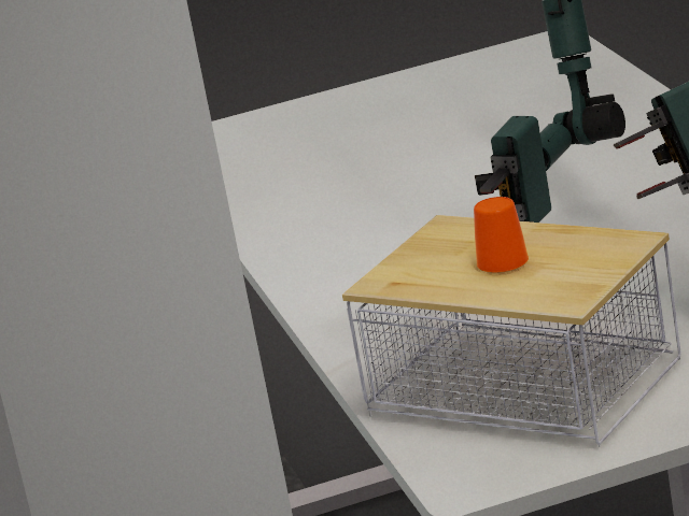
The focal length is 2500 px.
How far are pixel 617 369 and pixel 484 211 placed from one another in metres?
0.27

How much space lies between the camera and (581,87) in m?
3.75

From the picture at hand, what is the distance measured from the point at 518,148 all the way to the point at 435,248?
0.799 ft

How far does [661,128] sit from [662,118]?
36mm

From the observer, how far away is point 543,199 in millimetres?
3665

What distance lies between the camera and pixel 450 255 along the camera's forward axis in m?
3.41

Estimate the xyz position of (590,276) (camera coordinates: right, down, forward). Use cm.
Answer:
(32.1, 2.5, 326.5)

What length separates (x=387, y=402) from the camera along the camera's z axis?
11.114ft

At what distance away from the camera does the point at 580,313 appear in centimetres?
317.0

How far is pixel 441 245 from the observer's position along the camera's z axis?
344.1 cm

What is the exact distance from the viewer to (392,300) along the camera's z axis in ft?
10.85

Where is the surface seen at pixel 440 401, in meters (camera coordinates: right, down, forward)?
(0.130, 0.193, 3.366)

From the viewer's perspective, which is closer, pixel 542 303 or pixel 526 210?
pixel 542 303

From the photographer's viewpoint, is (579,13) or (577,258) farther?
(579,13)

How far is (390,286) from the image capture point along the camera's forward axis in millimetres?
3346

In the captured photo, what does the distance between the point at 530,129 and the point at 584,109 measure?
6.45 inches

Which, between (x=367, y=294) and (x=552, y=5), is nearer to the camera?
(x=367, y=294)
